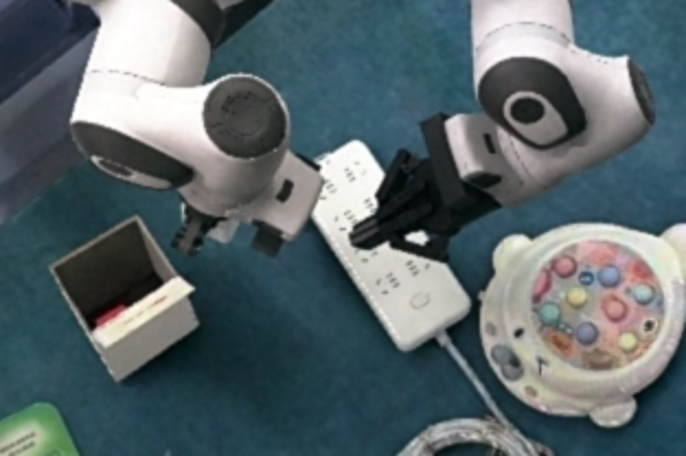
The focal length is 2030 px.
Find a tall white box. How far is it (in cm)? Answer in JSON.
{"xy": [90, 268], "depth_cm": 208.4}
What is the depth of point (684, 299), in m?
2.181
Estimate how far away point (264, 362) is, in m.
2.188
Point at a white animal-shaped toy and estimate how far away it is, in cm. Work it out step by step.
Pixel: (542, 340)
Edges: (479, 325), (683, 325)
Span in the image = 683 - 479 = 204 px
True span ~ 21.8 cm
Distance from the camera = focal length * true span / span in the image = 2030 * 21.8 / 204 = 216.9 cm
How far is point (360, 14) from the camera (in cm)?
233.2
